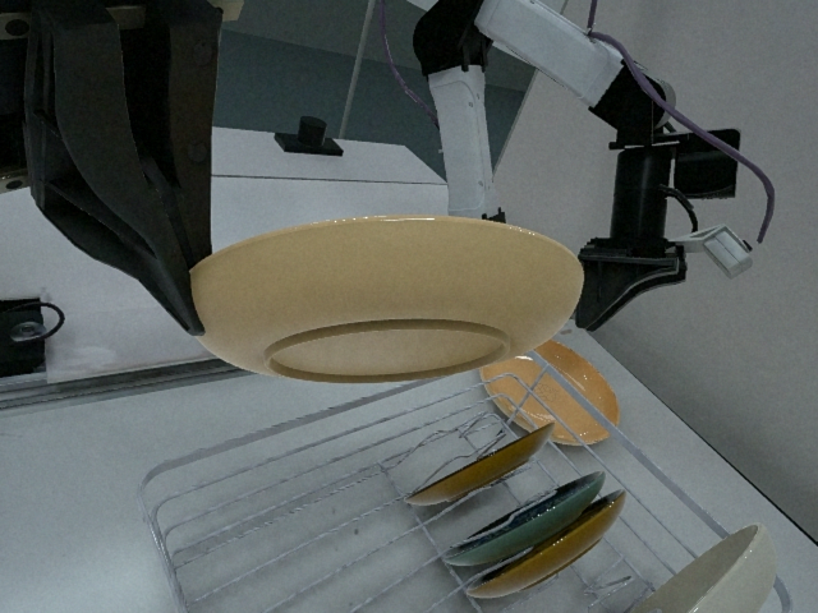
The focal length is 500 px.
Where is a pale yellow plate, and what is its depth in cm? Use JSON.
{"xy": [345, 286], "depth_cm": 17.3}
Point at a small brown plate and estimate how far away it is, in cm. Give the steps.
Location: (497, 468)
Opposite edges: (419, 504), (549, 437)
Size in pixels = sqrt((549 - 419)^2 + (504 - 437)^2) = 146 px
Physical size ≈ 12.2 cm
Distance from the camera = focal length * physical size / size in pixels = 500 * 12.2 / 146 = 41.8 cm
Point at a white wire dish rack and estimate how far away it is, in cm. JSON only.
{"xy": [669, 484], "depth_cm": 45.1}
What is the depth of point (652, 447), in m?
0.661
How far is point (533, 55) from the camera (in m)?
0.566
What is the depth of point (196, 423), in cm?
48.5
